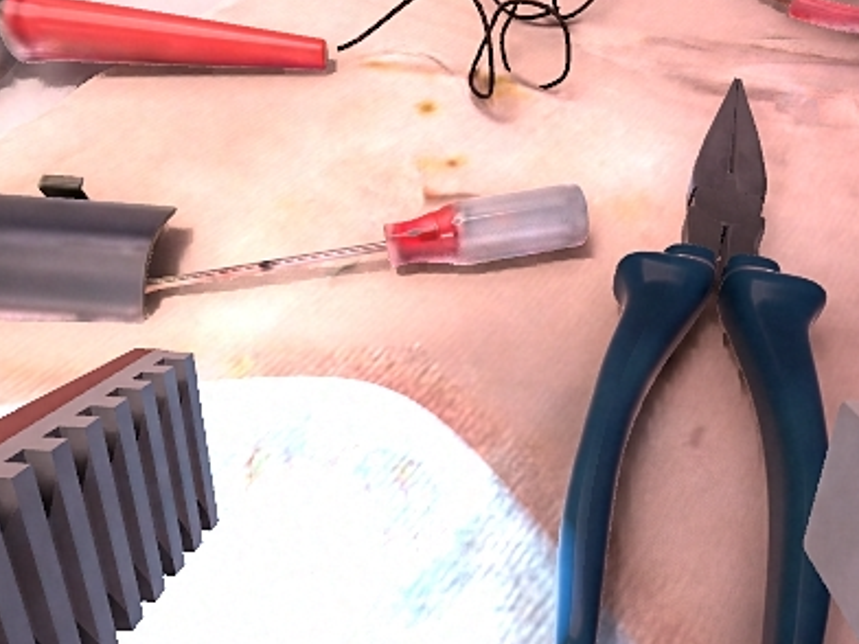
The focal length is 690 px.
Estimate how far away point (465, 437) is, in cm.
16.4
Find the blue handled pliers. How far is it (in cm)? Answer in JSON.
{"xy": [752, 307], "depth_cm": 16.4}
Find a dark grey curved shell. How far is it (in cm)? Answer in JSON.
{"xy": [93, 253], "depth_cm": 18.0}
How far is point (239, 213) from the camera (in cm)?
20.5
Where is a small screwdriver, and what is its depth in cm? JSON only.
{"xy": [485, 242], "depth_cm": 18.6}
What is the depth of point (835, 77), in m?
0.25
